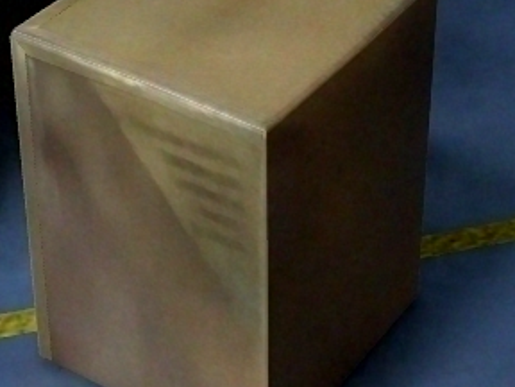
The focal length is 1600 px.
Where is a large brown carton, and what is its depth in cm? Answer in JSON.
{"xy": [192, 61], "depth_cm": 197.7}
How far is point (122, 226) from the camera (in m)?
2.07
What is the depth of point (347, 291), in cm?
219.7
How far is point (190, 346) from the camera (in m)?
2.11
